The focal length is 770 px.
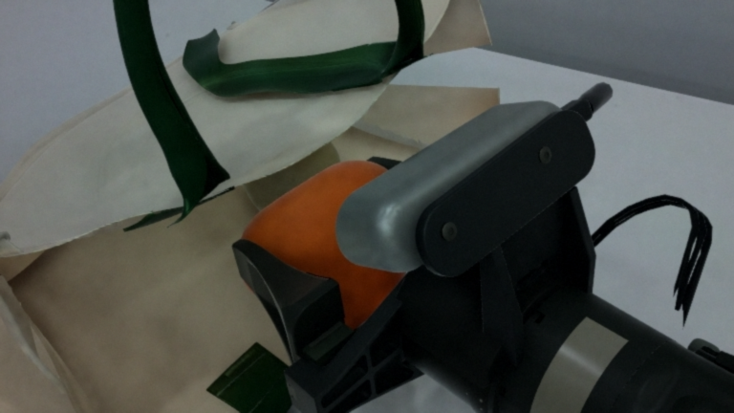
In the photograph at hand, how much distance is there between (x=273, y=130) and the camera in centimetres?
41.6

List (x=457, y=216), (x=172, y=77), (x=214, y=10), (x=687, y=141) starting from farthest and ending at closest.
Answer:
(x=214, y=10), (x=687, y=141), (x=172, y=77), (x=457, y=216)

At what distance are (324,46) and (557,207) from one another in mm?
244

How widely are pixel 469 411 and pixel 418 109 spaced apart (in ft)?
0.682

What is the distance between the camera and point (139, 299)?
1.399ft

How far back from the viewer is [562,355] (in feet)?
0.822

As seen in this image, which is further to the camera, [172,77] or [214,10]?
[214,10]

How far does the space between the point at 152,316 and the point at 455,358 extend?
0.697ft

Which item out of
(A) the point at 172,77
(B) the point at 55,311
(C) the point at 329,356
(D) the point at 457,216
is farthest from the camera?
(A) the point at 172,77

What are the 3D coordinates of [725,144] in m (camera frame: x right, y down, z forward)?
(0.260, -0.045, 0.555)

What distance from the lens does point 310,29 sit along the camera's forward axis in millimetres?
480

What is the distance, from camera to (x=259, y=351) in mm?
405

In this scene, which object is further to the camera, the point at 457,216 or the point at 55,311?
the point at 55,311

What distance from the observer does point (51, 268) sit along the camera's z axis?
0.442 metres

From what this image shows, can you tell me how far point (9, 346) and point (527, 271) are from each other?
0.296 meters

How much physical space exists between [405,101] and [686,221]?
0.198m

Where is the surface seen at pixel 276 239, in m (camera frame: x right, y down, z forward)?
(-0.039, 0.014, 0.331)

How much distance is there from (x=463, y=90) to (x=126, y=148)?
21.4 cm

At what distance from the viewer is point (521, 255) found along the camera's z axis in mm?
254

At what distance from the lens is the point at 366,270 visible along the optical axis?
334 mm

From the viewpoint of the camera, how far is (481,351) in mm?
261

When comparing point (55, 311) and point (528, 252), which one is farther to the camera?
point (55, 311)

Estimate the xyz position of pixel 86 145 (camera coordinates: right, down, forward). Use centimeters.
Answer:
(-17.5, -3.8, 47.8)
